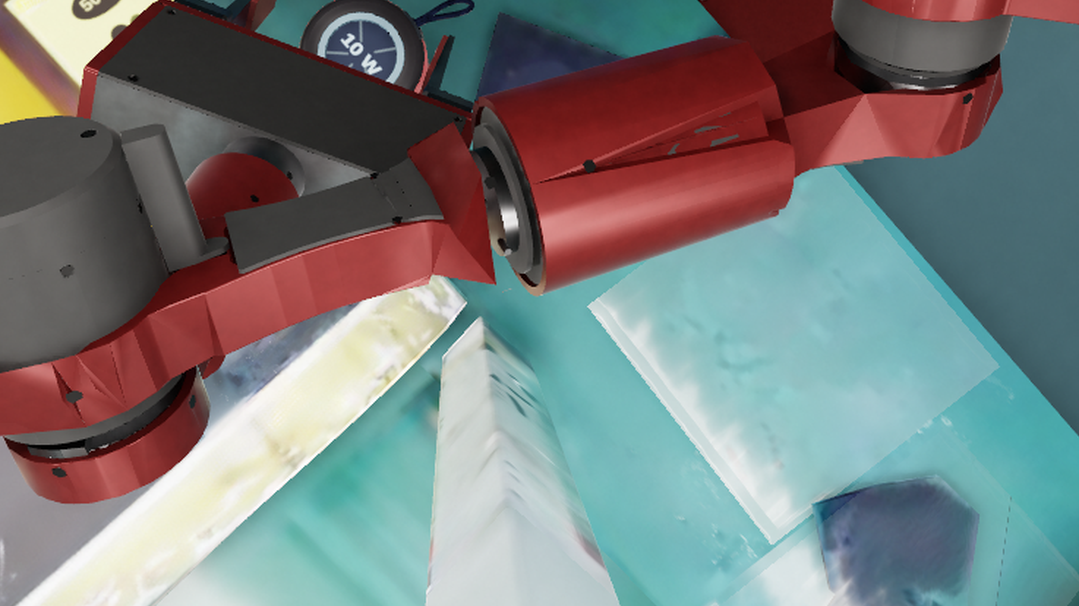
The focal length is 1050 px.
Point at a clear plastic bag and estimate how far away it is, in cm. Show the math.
Location: (816, 362)
Endpoints: (679, 425), (904, 251)
Size in the image = sqrt((904 - 679)^2 + (425 - 251)^2) = 284 px
Actual size: about 20.8 cm
Distance = focal length * actual size / size in the image = 1050 * 20.8 / 284 = 76.9 cm
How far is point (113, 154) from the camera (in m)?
0.29
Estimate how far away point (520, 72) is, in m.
0.73
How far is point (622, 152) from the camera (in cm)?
34.0
